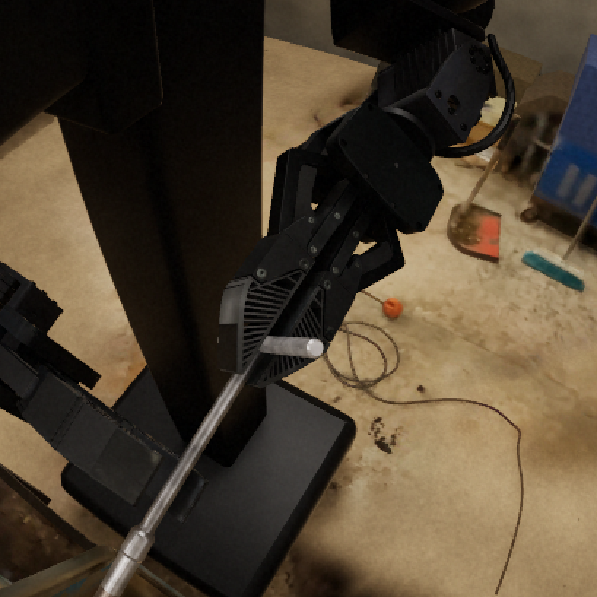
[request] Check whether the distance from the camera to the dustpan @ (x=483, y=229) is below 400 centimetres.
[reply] Yes.
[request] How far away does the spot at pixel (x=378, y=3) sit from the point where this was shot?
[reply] 28.1 centimetres.
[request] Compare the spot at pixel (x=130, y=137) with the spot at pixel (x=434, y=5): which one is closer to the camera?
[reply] The spot at pixel (x=434, y=5).
